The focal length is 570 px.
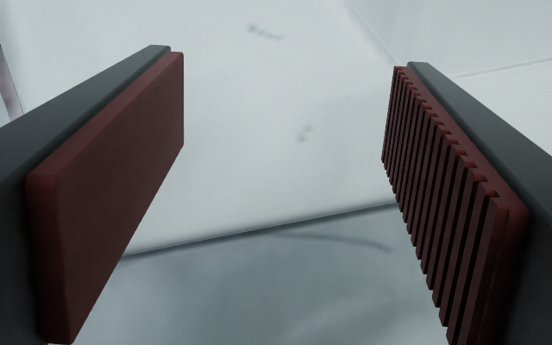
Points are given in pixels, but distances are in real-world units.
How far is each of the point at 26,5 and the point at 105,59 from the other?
0.112ft

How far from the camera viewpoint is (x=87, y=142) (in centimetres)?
6.7

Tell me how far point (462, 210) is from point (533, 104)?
119mm

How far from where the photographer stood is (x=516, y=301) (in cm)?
5.8

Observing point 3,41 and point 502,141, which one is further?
point 3,41

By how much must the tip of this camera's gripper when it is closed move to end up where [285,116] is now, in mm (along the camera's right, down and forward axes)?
(1, -2, 46)

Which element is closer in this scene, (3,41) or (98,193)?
(98,193)

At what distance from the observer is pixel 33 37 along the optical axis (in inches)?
7.10

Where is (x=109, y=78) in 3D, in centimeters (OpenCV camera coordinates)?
(-2.7, -1.5, 9.2)

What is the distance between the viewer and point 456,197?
0.232 ft

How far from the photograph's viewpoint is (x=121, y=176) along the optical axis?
0.08 metres

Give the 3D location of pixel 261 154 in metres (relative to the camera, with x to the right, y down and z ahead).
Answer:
(-0.004, -0.005, 0.167)

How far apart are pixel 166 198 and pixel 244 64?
4.8 cm

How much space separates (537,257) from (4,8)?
0.18 meters

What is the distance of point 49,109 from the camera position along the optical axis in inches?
2.96

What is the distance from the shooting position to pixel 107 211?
75 millimetres

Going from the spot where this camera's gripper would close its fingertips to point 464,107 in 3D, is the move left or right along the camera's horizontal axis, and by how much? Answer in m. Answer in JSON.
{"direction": "right", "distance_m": 0.027}

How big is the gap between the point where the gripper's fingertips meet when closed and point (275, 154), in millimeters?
43

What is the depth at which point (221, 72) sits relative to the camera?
175mm

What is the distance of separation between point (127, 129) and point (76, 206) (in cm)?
2.1

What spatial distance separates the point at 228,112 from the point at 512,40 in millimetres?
81

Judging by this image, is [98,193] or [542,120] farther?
[542,120]

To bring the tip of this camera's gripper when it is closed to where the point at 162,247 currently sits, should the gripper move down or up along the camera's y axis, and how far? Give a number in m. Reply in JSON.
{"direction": "down", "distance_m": 0.035}

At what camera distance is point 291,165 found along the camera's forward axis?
166mm

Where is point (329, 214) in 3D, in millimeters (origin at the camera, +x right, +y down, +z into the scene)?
(15, 12, 162)
